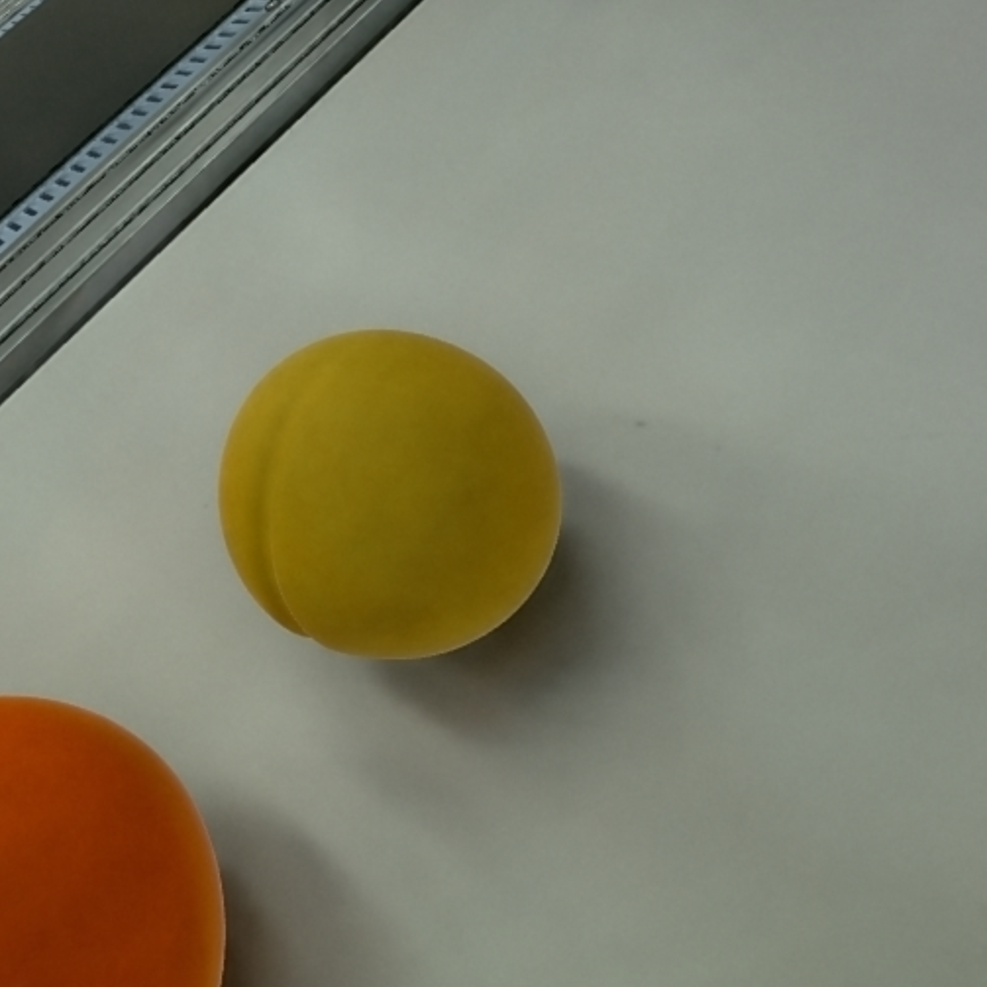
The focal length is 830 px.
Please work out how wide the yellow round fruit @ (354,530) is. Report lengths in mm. My estimate is 56 mm.
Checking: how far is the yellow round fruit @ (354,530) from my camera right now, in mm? It's 121 mm away.
